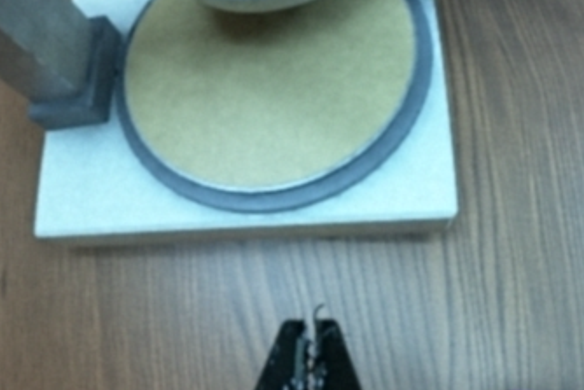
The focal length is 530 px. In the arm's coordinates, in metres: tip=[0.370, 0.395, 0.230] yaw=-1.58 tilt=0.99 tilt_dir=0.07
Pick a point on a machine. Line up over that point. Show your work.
Machine: at (175, 160)
Spot straight below the gripper: (358, 336)
Gap right in the image: about -0.092 m
Gap up in the image: about 0.092 m
Image right, in the arm's axes = (cos(yaw), sin(yaw)) = (cos(-1.58), sin(-1.58)) = (-0.009, -1.000)
Image up, in the arm's axes = (-sin(yaw), cos(yaw)) = (1.000, -0.009)
Move = gap right * image right + gap up * image up = -0.092 * (-0.009, -1.000) + 0.092 * (1.000, -0.009) = (0.093, 0.091) m
New position = tip + move = (0.370, 0.395) + (0.093, 0.091) = (0.463, 0.486) m
Length of the move = sqrt(0.093^2 + 0.091^2) = 0.130 m
Already lined up (within 0.02 m)? 0.130 >= 0.02, so no
